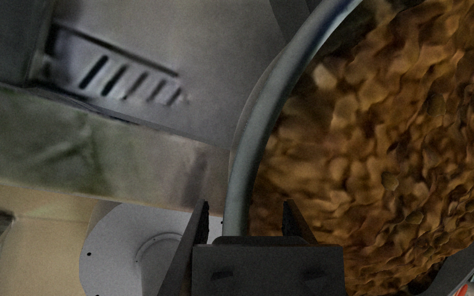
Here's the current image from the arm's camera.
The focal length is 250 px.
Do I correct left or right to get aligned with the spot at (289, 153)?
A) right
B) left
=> A)
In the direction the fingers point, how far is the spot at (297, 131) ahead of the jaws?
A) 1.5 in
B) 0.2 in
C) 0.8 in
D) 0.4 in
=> C)
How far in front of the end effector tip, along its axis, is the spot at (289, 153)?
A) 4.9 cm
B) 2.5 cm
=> B)
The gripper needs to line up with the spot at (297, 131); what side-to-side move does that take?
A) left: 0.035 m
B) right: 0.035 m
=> B)
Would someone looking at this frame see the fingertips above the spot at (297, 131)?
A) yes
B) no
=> B)
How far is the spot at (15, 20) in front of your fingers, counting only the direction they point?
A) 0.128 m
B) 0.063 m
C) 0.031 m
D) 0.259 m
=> B)
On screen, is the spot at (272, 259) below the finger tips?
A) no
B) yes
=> B)
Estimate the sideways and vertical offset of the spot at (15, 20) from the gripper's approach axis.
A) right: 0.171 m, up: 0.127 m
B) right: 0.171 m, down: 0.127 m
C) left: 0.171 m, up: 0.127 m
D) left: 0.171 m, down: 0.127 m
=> C)
